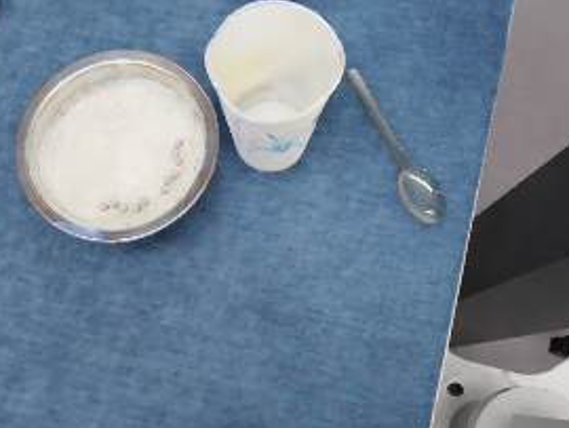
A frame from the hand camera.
Estimate how far from the lens point (511, 325) is.
Around 28.0 in
How far is the white cup at (289, 79) to the metal spoon at (411, 188)?
Around 4.5 in
does the white cup at (289, 79) sit closer to the lens than point (447, 395) does
Yes
How far does point (45, 32) lie from the point of view of this shot?
Around 15.0 in
Say which is more distant from the camera: point (416, 386) or the metal spoon at (411, 188).
The metal spoon at (411, 188)
